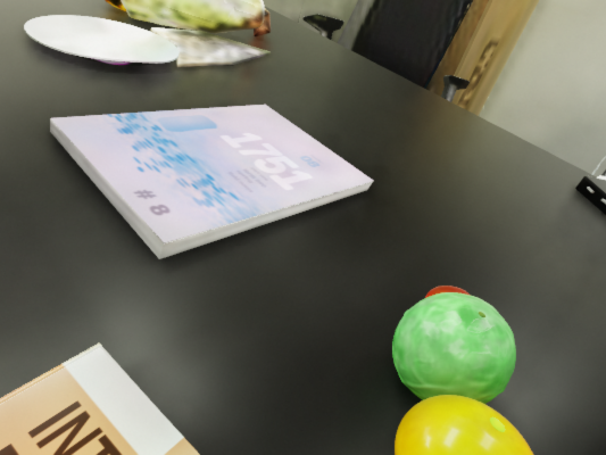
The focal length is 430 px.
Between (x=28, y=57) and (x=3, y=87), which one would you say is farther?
(x=28, y=57)

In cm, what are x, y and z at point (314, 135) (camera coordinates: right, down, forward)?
(1.6, -12.9, 61.4)

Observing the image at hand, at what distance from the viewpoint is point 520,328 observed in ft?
1.287

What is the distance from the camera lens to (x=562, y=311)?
0.433m

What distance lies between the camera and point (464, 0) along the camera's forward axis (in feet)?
5.076

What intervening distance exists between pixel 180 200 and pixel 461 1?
5.182 feet

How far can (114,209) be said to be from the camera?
369mm

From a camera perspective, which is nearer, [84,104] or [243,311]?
[243,311]

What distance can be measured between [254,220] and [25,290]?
0.587 feet

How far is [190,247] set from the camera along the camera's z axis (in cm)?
35.3

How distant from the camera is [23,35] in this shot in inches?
24.00

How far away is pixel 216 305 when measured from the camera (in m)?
0.316

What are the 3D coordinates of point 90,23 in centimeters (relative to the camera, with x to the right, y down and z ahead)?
(-34.1, -32.7, 70.2)

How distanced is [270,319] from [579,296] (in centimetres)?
35.5

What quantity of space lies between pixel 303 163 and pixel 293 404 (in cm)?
29.5

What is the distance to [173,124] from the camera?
0.489m

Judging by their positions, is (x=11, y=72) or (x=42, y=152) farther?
(x=11, y=72)
